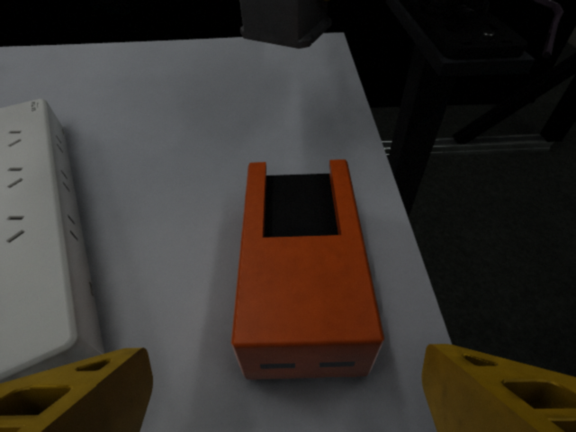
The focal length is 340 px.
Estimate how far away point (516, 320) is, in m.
0.80
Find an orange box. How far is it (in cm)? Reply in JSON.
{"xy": [285, 255], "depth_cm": 13.8}
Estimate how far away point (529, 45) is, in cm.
124.4
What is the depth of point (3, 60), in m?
0.36
